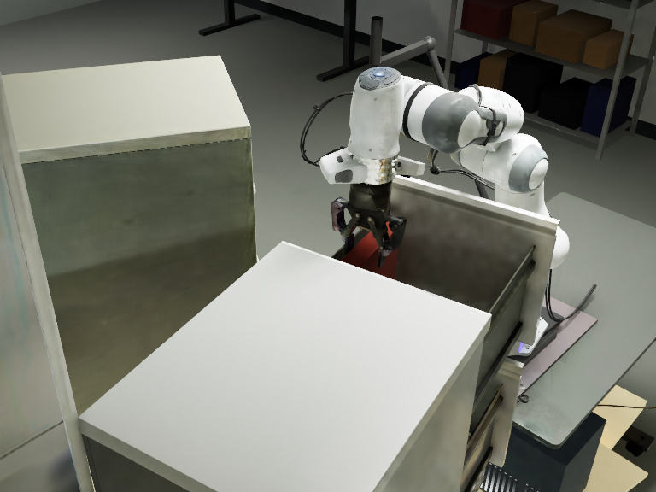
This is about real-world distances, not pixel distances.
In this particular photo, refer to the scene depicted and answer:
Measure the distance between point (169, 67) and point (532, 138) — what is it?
0.82 metres

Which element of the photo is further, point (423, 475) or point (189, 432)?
point (423, 475)

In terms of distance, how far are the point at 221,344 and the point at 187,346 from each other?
0.05 m

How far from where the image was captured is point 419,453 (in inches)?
41.49

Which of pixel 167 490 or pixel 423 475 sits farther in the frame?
pixel 423 475

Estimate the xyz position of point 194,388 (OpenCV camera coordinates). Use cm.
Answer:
(-17.8, 19.0, 104.8)

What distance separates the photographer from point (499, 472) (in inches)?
101.17

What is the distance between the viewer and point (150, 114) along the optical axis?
1.53 metres

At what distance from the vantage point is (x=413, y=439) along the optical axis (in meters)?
1.00

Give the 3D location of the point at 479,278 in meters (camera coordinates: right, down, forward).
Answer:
(0.311, 0.066, 1.607)

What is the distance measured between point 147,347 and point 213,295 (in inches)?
7.60

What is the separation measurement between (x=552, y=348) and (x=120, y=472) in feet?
4.70

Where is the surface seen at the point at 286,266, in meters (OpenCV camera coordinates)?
(-0.067, 0.034, 1.277)

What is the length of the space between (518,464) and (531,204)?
1065 mm

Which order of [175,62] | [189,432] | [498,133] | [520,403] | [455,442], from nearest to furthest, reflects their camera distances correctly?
[189,432], [455,442], [498,133], [175,62], [520,403]

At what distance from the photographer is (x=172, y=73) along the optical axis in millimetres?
1708

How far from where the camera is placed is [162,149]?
4.839 ft

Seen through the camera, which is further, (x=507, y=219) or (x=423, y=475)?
(x=507, y=219)

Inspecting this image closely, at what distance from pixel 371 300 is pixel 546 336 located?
1.09 m

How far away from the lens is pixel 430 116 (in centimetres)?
126.9

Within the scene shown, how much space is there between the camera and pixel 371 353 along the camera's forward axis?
1.11 m

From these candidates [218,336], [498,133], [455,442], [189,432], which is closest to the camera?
[189,432]

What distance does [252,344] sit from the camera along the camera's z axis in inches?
44.10
